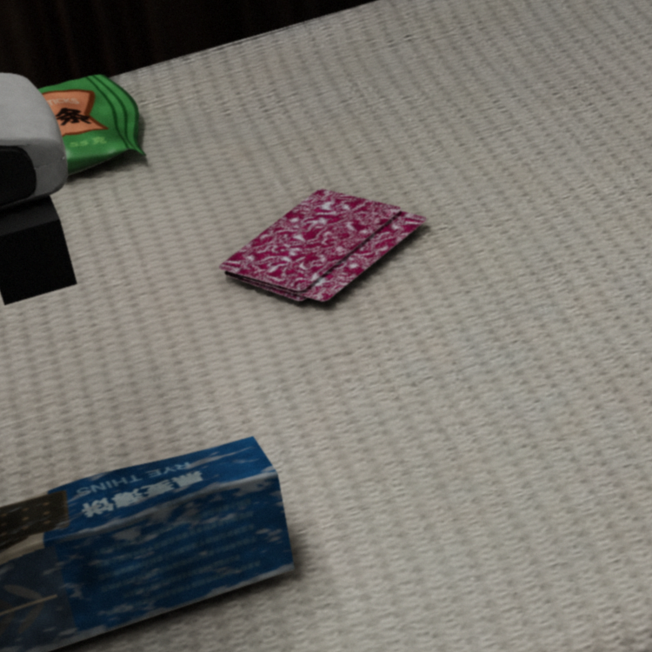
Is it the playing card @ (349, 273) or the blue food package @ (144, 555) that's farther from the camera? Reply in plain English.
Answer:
That's the playing card.
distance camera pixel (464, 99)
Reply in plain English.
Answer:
Around 107.6 cm.
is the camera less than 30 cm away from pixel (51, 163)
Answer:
Nope.
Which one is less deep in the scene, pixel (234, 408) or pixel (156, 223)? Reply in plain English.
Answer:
That's pixel (234, 408).
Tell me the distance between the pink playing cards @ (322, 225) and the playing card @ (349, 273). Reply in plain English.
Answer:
It comes to 4.9 cm.
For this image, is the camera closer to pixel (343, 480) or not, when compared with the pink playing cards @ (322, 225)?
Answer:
Yep.
